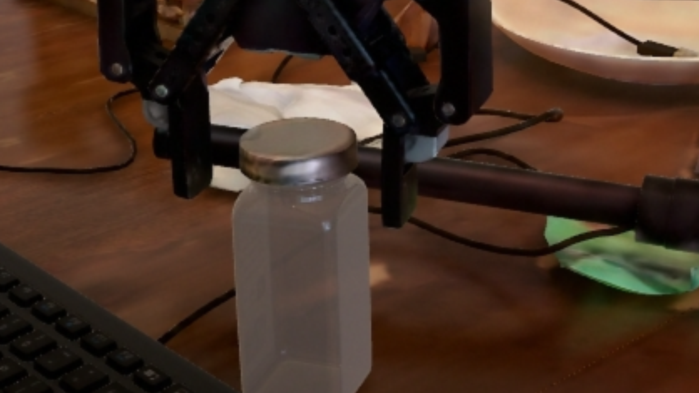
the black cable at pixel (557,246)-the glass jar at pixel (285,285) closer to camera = glass jar
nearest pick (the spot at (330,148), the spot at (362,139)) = spot at (330,148)
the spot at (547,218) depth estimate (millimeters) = 776
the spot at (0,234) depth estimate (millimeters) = 791
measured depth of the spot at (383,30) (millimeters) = 583
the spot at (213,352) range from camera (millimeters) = 678
